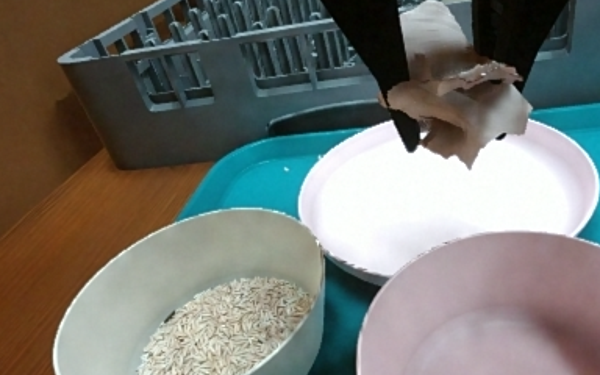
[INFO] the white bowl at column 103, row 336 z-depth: 0.228 m
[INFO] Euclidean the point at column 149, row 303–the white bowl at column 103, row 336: 0.030 m
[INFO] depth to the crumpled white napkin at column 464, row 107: 0.114 m
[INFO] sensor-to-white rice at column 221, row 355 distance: 0.217 m
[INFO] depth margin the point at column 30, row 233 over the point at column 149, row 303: 0.150 m
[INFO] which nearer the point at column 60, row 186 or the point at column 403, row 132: the point at column 403, row 132
